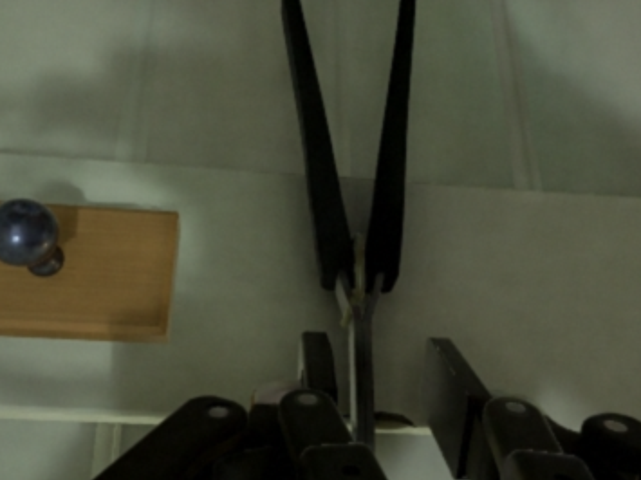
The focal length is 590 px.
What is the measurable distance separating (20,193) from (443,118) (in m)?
0.18

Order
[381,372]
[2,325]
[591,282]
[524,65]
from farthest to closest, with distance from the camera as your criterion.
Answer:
[524,65] → [591,282] → [381,372] → [2,325]

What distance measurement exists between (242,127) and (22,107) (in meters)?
0.09

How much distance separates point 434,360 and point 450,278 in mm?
59

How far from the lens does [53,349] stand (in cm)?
18.2

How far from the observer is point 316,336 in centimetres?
15.9

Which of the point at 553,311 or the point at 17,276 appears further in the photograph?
the point at 553,311

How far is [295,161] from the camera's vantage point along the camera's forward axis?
0.25 meters

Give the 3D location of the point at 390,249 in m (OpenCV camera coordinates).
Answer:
(0.022, 0.003, 0.184)

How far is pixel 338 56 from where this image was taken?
0.28 m

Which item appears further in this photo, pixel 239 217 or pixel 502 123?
pixel 502 123

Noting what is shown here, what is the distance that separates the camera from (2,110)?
23.8cm

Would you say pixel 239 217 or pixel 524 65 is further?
pixel 524 65

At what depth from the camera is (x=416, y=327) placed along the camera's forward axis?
204mm

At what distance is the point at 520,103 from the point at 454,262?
0.10 meters

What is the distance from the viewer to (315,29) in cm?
27.9

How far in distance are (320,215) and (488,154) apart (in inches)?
4.39

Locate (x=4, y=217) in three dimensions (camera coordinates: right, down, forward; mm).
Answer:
(-85, -6, 152)

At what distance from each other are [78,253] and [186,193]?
45 millimetres

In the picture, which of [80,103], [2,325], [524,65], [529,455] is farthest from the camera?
[524,65]

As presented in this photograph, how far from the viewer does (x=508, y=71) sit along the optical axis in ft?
0.94

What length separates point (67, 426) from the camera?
19.4cm

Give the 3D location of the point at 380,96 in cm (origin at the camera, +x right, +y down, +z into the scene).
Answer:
(2.6, -6.4, 26.9)
